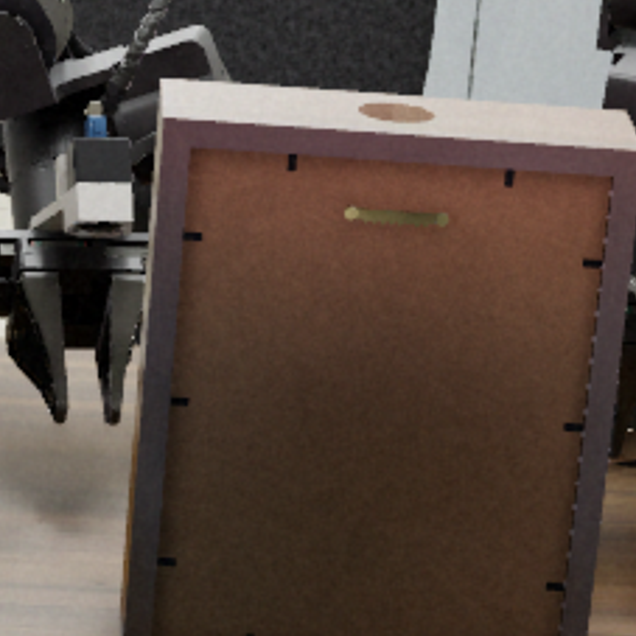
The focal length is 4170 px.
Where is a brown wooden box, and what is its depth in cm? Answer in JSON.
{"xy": [284, 486], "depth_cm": 195.9}
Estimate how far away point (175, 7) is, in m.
3.155
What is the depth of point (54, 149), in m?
2.223
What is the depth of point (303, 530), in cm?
196.7
